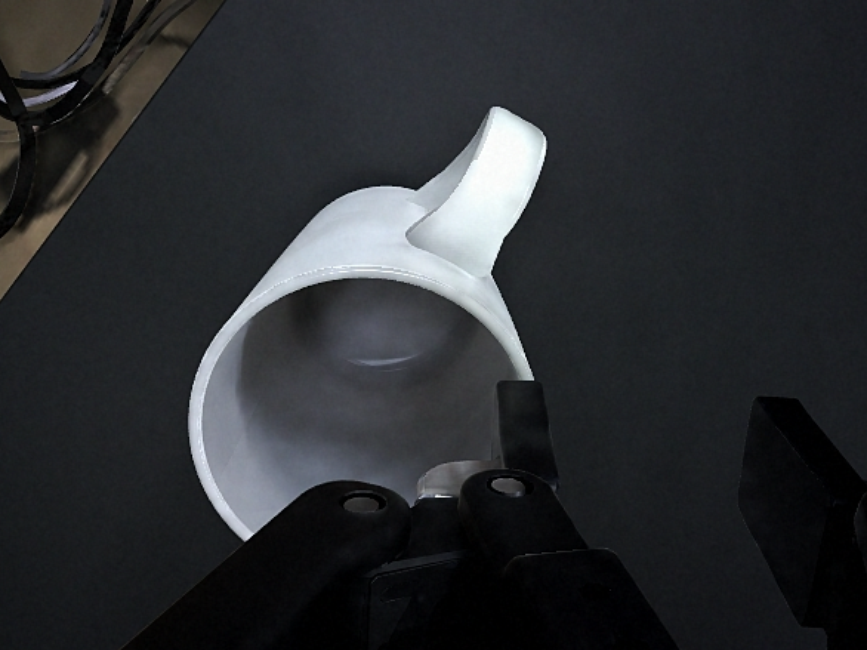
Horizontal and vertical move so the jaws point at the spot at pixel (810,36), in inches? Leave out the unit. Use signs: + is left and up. -3.3, 2.3
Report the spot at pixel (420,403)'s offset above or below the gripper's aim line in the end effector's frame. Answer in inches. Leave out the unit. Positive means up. -2.3
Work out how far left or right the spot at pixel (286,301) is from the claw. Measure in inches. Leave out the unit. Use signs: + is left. 3.5
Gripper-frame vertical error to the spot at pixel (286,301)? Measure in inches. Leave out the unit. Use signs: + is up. -1.0
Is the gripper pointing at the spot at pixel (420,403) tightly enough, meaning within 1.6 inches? nope
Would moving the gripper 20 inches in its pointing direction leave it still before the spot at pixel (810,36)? nope
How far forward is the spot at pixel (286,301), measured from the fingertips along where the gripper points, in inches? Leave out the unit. 6.4
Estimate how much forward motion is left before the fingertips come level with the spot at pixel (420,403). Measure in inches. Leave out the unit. 6.0
